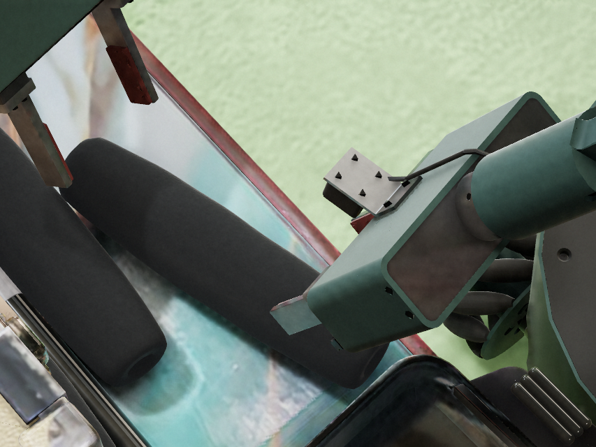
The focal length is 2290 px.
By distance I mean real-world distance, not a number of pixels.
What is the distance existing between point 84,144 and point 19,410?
31.5cm

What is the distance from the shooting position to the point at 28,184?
1.379 meters

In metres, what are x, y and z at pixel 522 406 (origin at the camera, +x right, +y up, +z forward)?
(0.129, -0.106, 1.319)

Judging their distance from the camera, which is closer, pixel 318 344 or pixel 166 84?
pixel 318 344

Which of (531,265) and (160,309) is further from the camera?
(531,265)

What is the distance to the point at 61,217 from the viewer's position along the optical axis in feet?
4.501

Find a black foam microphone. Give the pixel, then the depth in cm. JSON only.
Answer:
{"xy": [112, 312], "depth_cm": 134.6}

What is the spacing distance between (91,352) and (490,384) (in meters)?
0.234

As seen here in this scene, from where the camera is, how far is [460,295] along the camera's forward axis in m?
1.160

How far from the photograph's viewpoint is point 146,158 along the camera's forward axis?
1441mm

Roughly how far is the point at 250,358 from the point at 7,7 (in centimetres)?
27.7

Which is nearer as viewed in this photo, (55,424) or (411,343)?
(55,424)

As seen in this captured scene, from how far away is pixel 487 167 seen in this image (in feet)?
3.762

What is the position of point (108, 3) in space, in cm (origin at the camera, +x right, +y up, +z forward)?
(-10.9, 12.7, 132.0)

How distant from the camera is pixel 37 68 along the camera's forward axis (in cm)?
146.7

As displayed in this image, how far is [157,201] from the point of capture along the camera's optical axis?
53.89 inches

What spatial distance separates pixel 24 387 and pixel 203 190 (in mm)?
339

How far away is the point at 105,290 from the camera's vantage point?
53.19 inches
